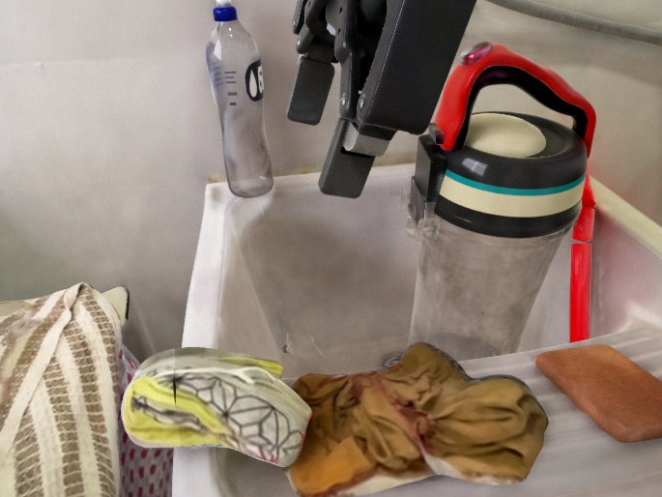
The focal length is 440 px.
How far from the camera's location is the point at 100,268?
64.5cm

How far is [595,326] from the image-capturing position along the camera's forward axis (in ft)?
1.76

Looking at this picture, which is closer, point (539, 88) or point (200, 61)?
point (539, 88)

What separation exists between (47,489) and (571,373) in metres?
0.46

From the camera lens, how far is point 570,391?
35.3 cm

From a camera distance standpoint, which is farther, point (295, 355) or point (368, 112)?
point (295, 355)

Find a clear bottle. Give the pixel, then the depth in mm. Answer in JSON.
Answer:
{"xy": [237, 103], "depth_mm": 482}

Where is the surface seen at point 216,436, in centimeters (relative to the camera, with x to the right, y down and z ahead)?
(-7.2, 11.8, 27.4)

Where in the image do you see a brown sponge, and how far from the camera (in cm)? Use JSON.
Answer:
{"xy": [627, 401], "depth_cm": 33.3}

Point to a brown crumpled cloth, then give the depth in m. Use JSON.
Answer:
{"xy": [375, 421], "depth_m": 0.306}

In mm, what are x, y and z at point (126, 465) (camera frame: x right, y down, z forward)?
(-259, 274, 548)

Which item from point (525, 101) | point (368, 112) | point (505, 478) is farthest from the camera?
point (525, 101)

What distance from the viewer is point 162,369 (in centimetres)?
28.7

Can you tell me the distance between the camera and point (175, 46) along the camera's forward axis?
49.2cm

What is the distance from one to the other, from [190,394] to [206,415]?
0.02m

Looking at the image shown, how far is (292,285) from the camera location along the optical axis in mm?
647

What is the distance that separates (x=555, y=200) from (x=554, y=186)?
0.57 inches

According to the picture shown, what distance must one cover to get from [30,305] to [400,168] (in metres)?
0.51

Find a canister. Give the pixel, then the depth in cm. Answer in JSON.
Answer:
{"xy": [514, 210], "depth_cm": 40.1}

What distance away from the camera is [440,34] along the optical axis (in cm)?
15.5

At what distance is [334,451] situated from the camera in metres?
0.29
